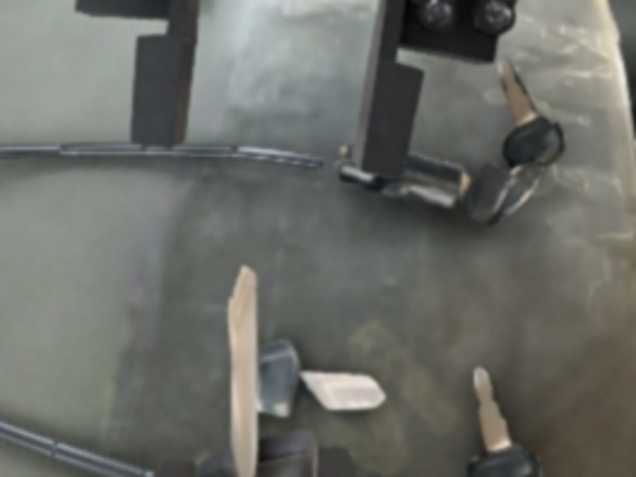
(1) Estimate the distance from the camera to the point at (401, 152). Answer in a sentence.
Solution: The point at (401, 152) lies at roughly 107 millimeters from the camera.
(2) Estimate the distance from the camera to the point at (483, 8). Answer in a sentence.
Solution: The point at (483, 8) lies at roughly 101 millimeters from the camera.
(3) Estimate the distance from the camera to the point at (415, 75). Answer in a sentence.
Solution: The point at (415, 75) lies at roughly 104 millimeters from the camera.
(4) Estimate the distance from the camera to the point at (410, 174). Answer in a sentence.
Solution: The point at (410, 174) lies at roughly 247 millimeters from the camera.
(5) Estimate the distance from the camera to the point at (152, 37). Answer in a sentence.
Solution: The point at (152, 37) lies at roughly 101 millimeters from the camera.
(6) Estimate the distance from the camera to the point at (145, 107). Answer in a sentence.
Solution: The point at (145, 107) lies at roughly 104 millimeters from the camera.
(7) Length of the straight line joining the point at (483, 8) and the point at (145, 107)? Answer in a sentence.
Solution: distance from the point at (483, 8) to the point at (145, 107) is roughly 58 millimeters
